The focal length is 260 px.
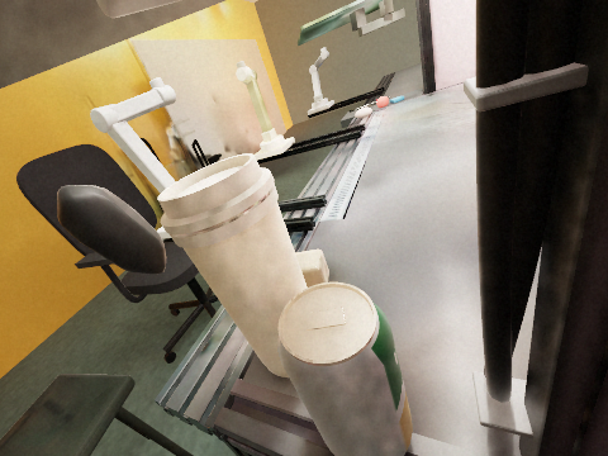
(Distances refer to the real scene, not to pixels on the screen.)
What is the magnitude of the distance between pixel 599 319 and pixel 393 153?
2.037 ft

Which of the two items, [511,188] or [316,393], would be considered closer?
[511,188]

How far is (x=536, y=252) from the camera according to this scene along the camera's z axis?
0.098 metres

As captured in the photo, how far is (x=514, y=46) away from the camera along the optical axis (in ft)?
0.223

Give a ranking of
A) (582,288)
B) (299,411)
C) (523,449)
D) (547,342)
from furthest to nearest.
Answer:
(299,411) > (523,449) > (547,342) > (582,288)

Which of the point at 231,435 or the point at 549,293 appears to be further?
the point at 231,435

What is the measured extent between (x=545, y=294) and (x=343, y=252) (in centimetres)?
28.4

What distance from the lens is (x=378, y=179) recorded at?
1.847 ft

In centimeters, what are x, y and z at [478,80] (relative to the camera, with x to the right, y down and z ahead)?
(4.5, -3.9, 7.6)

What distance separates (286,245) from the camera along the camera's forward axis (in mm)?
197

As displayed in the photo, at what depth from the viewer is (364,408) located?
135 mm

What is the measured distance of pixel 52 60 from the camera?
0.396 ft

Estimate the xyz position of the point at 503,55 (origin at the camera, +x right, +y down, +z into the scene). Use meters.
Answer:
(0.046, -0.041, 0.069)

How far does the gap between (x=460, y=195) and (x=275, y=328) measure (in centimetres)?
35.7

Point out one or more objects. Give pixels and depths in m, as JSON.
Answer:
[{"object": "cylindrical canister", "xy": [336, 388], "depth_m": 0.126}, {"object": "tumbler", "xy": [234, 196], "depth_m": 0.154}]

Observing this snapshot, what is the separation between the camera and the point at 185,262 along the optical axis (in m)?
1.126

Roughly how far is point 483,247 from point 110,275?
4.045ft

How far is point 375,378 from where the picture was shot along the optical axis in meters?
0.130
